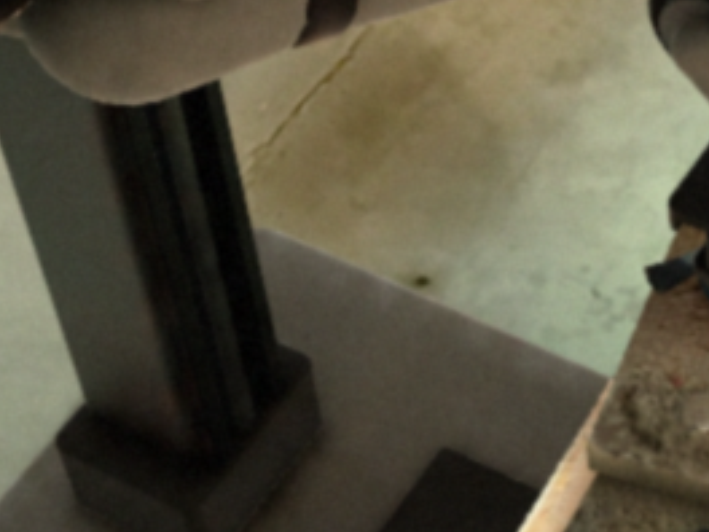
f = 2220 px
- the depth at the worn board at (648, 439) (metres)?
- 0.99 m.
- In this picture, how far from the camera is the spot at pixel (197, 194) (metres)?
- 1.42 m.
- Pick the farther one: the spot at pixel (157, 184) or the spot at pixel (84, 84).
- The spot at pixel (157, 184).
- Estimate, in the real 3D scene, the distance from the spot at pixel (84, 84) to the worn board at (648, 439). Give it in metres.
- 0.38 m.
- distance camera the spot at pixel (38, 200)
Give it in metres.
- 1.43 m.
